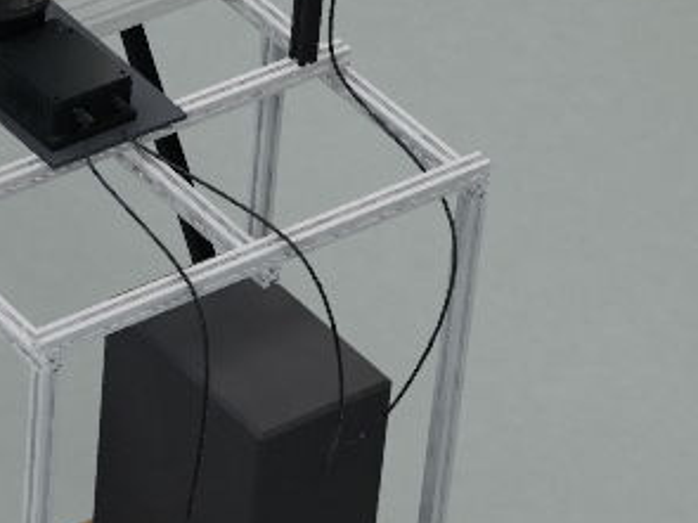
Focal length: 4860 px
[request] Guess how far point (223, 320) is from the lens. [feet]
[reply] 15.2
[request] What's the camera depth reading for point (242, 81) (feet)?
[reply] 14.9
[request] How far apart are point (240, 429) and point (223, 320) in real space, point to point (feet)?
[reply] 0.5
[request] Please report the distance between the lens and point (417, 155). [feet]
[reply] 14.8
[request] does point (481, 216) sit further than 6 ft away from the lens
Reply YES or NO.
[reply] YES.
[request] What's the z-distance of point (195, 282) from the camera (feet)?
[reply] 14.0
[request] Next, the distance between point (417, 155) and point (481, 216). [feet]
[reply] 0.3
